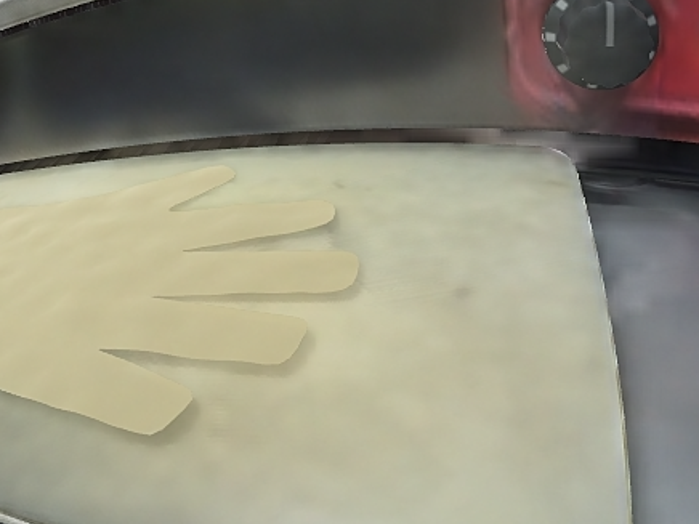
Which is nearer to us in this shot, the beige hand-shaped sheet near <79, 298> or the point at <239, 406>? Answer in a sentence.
Comparing how far the beige hand-shaped sheet near <79, 298> and the point at <239, 406> are from the camera, the nearer is the point at <239, 406>.
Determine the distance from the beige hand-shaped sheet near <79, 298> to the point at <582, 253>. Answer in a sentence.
The distance separating the beige hand-shaped sheet near <79, 298> and the point at <582, 253> is roughly 19.8 centimeters.
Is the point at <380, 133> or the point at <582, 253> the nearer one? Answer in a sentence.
In the comparison between the point at <380, 133> and the point at <582, 253>, the closer to the camera is the point at <582, 253>.
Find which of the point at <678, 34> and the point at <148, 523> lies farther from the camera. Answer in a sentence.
When the point at <678, 34> and the point at <148, 523> are compared by camera distance, the farther is the point at <678, 34>.
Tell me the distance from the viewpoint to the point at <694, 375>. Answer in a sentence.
The point at <694, 375> is at a depth of 18.1 centimeters.
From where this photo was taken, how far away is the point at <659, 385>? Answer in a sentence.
The depth of the point at <659, 385> is 18.0 centimeters.
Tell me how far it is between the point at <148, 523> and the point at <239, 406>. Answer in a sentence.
From the point at <148, 523> to the point at <239, 406> it is 4.6 centimeters.
